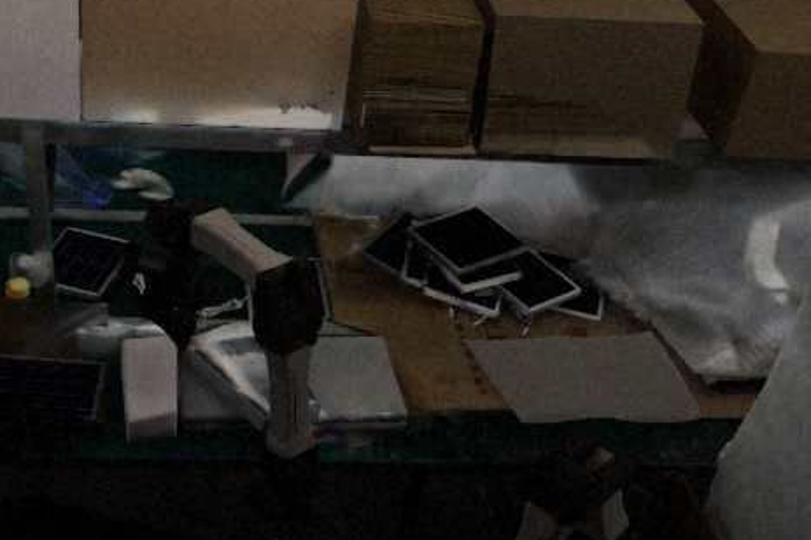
> How much jaw opening does the white block located at <158, 391> require?
[A] 0.18 metres [B] 0.33 metres [C] 0.05 metres [D] 0.10 metres
D
> If I'm looking through this camera, how far away is the light grey sheet located at <570, 370>?
[A] 2.39 metres [B] 1.61 metres
A
> depth from camera for the white block located at <158, 391>
[A] 2.17 metres [B] 1.46 metres
A
